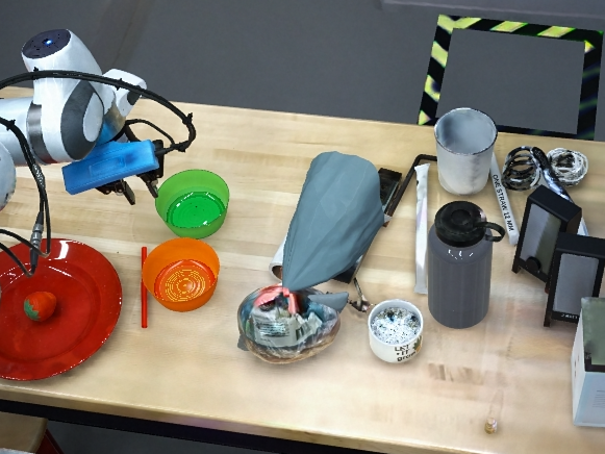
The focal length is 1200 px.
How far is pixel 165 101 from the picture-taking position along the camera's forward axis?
1.573m

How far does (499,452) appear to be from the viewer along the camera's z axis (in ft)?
5.471

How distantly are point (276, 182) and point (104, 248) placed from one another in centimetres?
30.0

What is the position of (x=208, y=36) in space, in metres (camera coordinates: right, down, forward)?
(-0.281, -0.571, 3.610)

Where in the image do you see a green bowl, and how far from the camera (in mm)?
(204,215), 1951 mm

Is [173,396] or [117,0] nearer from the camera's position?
[173,396]

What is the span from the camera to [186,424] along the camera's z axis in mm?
1765

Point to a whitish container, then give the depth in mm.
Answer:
(461,127), 1933 mm

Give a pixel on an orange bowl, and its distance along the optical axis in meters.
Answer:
(190, 260), 1.896 meters

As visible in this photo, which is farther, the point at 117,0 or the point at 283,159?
the point at 117,0

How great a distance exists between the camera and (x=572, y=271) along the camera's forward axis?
1683mm

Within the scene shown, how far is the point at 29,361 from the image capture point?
5.893 ft

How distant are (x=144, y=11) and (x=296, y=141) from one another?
1.795 metres

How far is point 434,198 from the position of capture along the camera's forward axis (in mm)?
1944

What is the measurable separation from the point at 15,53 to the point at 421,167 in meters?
1.998

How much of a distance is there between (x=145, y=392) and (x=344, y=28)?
2051 millimetres

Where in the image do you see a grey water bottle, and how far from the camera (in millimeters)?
(449,298), 1730 millimeters

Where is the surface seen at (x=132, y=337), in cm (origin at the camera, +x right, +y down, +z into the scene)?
(-25.7, 16.8, 182.3)

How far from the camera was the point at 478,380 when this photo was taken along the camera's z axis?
1.738m

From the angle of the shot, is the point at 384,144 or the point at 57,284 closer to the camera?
the point at 57,284

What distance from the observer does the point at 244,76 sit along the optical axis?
11.487 feet
